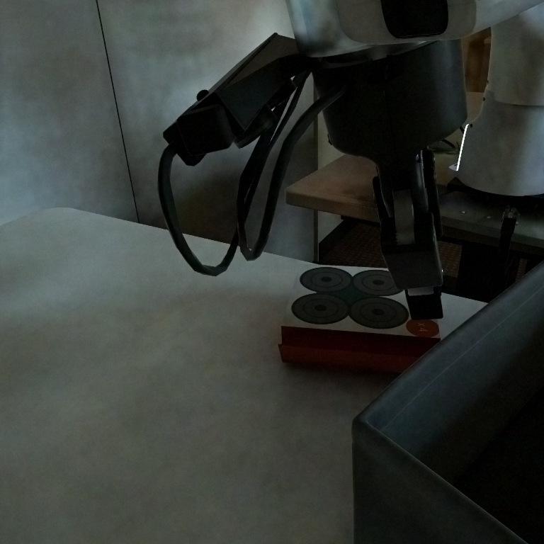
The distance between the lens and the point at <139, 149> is one hundred eighteen centimetres.
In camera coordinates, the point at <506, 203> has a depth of seventy-eight centimetres.
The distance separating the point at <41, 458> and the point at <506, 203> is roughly seventy-three centimetres.
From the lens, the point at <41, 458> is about thirty-four centimetres away.
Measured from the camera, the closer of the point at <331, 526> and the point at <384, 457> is the point at <384, 457>.
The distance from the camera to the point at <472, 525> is fifteen centimetres.
